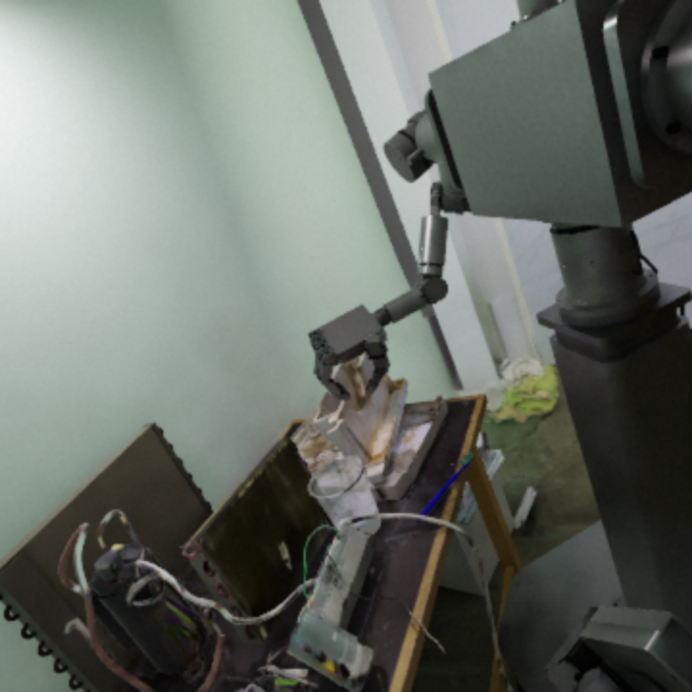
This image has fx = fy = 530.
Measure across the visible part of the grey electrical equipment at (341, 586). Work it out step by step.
True span ≈ 23.4 cm
Edge pixels: (325, 676), (352, 526)
Span in the image = √((352 − 325)² + (676 − 526)²) = 152 px
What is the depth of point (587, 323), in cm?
71.7
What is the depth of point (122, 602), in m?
0.795
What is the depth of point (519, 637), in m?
1.089
